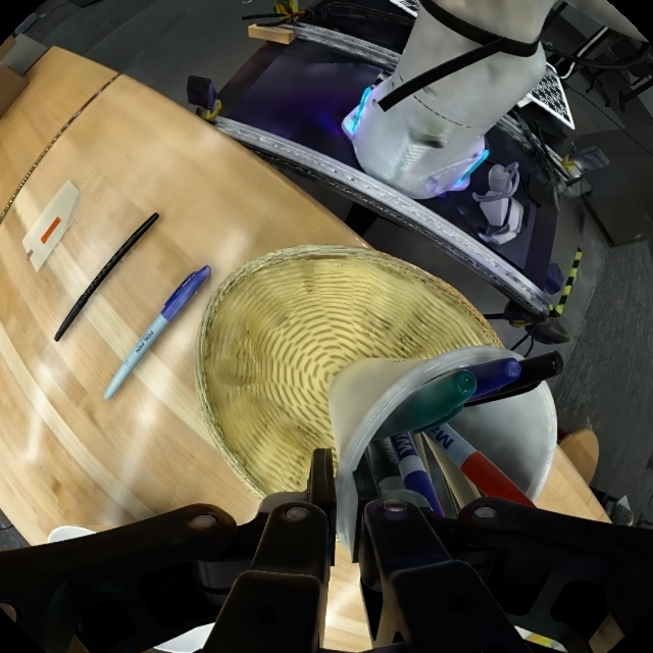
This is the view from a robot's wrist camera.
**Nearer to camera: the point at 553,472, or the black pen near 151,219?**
The black pen near 151,219

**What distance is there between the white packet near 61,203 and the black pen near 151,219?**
128mm

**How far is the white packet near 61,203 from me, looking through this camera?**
195mm

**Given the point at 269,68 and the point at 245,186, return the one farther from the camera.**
The point at 269,68

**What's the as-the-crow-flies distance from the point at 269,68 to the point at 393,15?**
234mm

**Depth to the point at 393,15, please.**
161mm

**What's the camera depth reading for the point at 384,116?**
246mm

